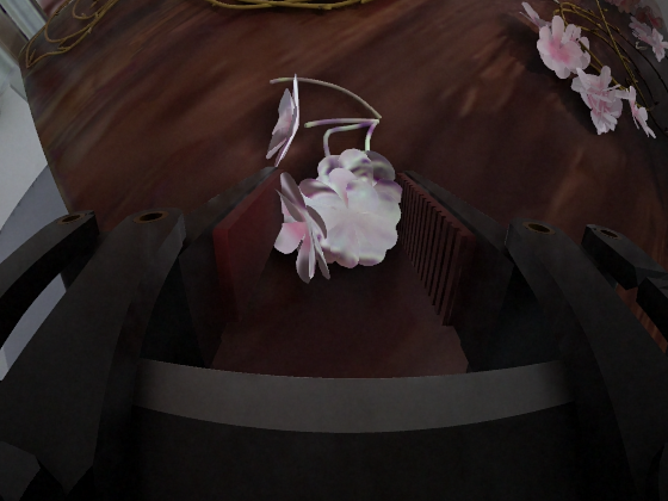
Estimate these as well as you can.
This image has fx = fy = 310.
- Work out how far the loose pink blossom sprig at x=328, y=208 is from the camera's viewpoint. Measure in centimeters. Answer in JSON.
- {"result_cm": 12}
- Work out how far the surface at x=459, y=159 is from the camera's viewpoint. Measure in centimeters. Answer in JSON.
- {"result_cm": 14}
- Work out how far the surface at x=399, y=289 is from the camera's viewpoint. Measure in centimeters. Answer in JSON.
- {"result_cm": 13}
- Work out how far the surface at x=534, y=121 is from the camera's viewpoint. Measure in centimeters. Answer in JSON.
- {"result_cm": 15}
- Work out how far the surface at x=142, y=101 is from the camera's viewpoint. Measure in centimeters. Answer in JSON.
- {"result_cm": 15}
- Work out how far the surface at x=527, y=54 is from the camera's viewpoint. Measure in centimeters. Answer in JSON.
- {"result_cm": 16}
